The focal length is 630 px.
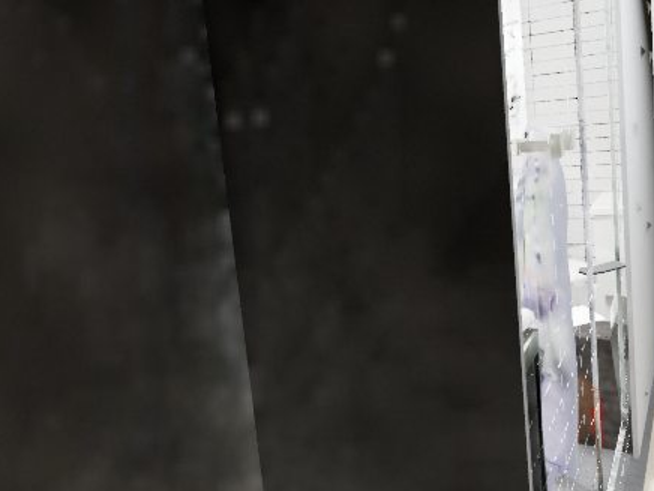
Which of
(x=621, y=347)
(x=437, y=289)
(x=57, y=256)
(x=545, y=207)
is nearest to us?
(x=57, y=256)

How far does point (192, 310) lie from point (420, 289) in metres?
0.37

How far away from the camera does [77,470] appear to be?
2.810 feet

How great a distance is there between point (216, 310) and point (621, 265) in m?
1.55

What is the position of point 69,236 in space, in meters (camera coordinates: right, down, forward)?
(-0.342, -0.014, 0.827)

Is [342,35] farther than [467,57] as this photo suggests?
Yes

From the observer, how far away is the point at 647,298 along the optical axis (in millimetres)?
2751

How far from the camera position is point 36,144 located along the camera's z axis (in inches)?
30.60

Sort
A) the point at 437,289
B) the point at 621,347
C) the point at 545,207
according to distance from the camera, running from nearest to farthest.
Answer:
the point at 437,289 → the point at 545,207 → the point at 621,347

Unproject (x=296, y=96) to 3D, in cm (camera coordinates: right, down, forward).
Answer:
(-5.0, -23.8, 98.4)

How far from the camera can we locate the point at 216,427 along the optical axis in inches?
43.34

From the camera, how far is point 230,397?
1130 mm

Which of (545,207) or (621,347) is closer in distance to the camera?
(545,207)

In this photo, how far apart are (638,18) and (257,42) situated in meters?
2.17

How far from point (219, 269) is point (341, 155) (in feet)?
0.99

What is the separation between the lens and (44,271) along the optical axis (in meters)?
0.80

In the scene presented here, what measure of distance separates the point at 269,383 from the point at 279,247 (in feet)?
0.85

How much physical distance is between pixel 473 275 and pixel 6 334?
61.5 centimetres

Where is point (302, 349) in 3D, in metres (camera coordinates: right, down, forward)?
(-0.044, 0.173, 1.098)

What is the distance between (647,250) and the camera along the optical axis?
9.121 feet

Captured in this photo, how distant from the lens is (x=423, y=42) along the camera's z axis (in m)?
0.86

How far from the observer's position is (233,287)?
112.6 cm

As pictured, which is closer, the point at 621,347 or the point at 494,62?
the point at 494,62
